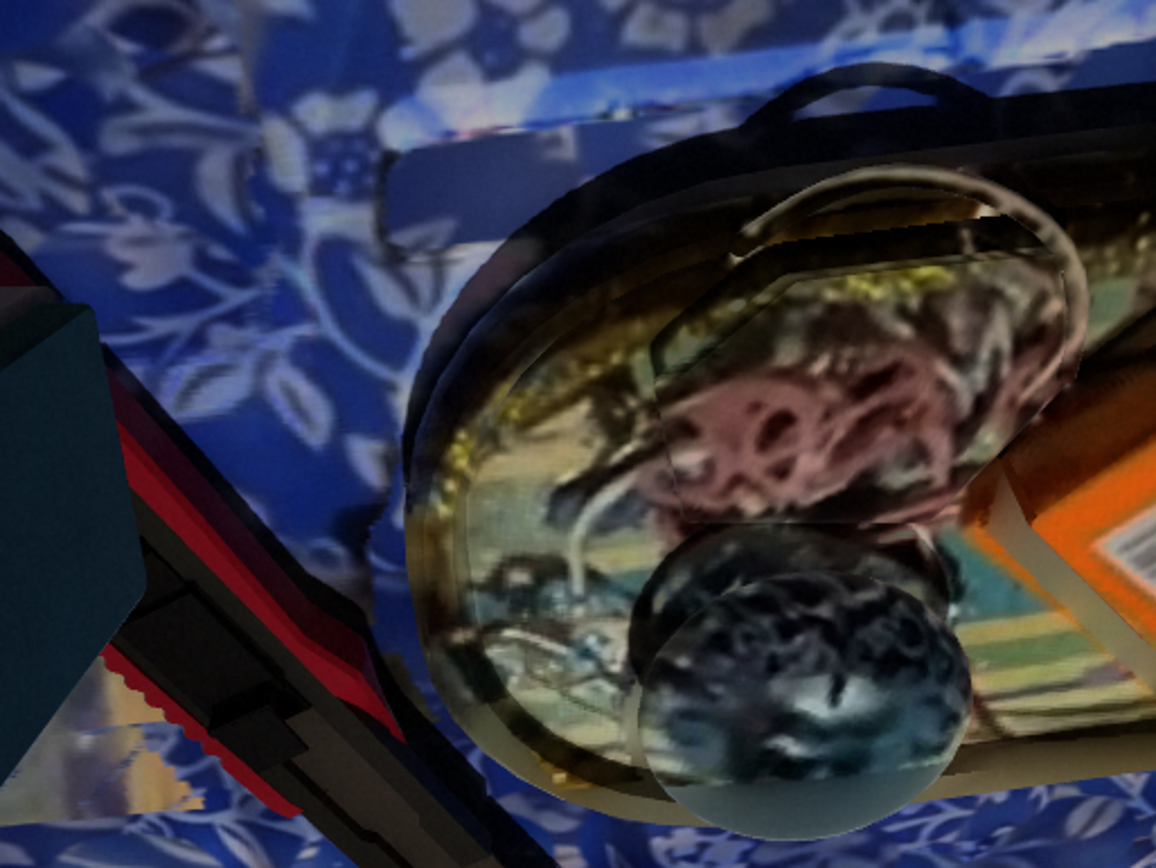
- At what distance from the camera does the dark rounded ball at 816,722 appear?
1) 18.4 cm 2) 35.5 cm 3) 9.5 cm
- 1) 18.4 cm
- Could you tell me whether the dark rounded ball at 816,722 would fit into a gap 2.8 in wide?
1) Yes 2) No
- 1) Yes
